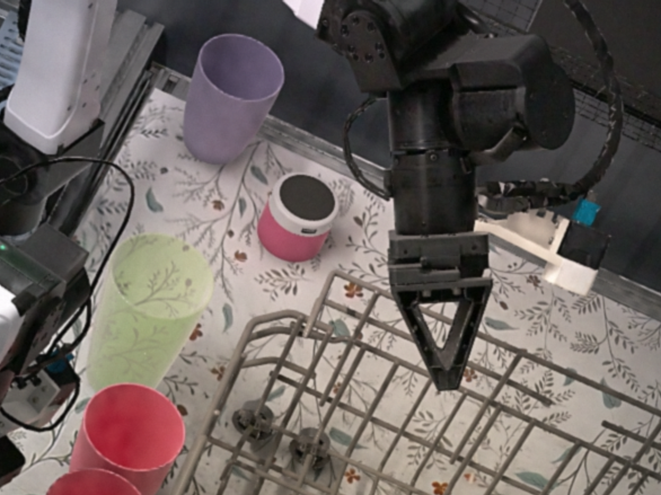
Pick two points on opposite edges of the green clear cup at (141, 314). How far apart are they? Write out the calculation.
Physical size ~ 7.8 cm
Edges: (98, 303), (193, 329)
Apparent size = sqrt((193 - 98)**2 + (329 - 303)**2) = 98 px
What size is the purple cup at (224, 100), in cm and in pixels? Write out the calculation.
Physical size ~ 11.9 cm
Edges: (196, 157), (255, 39)
Apparent size = sqrt((255 - 196)**2 + (157 - 39)**2) = 132 px
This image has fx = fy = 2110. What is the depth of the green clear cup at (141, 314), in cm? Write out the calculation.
Distance from the camera = focal length * physical size / apparent size = 2110 * 7.8 / 98 = 167.9 cm
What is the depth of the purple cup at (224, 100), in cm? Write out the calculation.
Distance from the camera = focal length * physical size / apparent size = 2110 * 11.9 / 132 = 190.2 cm
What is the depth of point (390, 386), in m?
1.83
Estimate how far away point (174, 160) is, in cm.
190.1
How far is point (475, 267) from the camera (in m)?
1.43
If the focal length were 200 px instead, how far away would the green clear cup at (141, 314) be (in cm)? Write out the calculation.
Distance from the camera = focal length * physical size / apparent size = 200 * 7.8 / 98 = 15.9 cm
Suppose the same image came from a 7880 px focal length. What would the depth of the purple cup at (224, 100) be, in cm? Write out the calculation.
Distance from the camera = focal length * physical size / apparent size = 7880 * 11.9 / 132 = 710.4 cm
